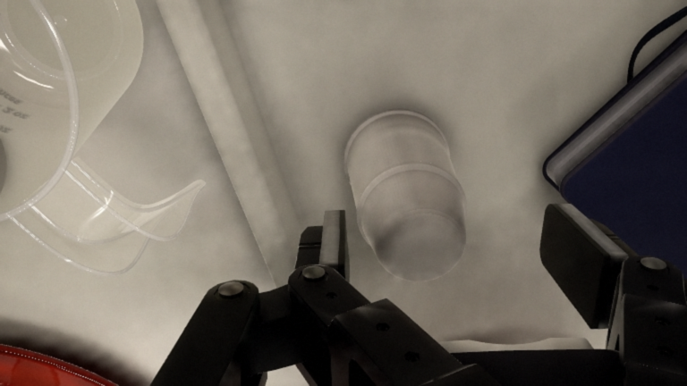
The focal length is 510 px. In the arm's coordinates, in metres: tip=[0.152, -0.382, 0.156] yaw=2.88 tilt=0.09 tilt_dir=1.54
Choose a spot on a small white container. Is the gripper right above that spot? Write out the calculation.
Small white container: pixel (398, 149)
Going straight down, the gripper lands at: (414, 160)
Offset right in the image ~ -0.011 m
Offset up in the image ~ 0.020 m
Image right, in the arm's axes = (cos(yaw), sin(yaw)) = (cos(2.88), sin(2.88)) = (-0.966, 0.259)
Image up, in the arm's axes = (-sin(yaw), cos(yaw)) = (-0.259, -0.966)
Move = offset right * image right + offset up * image up = -0.011 * (-0.966, 0.259) + 0.020 * (-0.259, -0.966) = (0.005, -0.022) m
Target = tip + move = (0.152, -0.382) + (0.005, -0.022) = (0.157, -0.404) m
Distance to move = sqrt(0.005**2 + (-0.022)**2) = 0.023 m
Lined up (within 0.02 m)? 0.023 >= 0.02, so no
